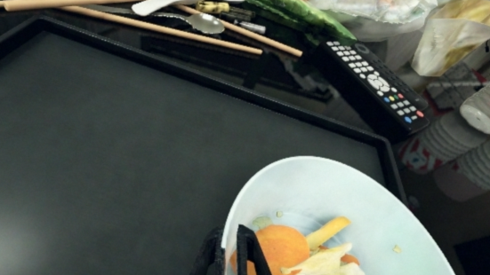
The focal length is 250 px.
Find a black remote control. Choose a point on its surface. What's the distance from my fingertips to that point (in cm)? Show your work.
Where the fingertips would meet: at (227, 238), depth ≈ 11.2 cm
Black remote control: at (389, 99), depth ≈ 30.2 cm
Ahead = object depth − fingertip depth = 30.2 − 11.2 = 19.0 cm
Right of the fingertips ≈ 19.3 cm
Down from the fingertips ≈ -8.3 cm
Total distance = √(ahead² + right² + down²) = √(19.0² + 19.3² + (-8.3)²) = 28.3 cm
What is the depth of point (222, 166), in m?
0.193
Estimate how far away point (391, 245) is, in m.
0.143
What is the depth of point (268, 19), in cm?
38.7
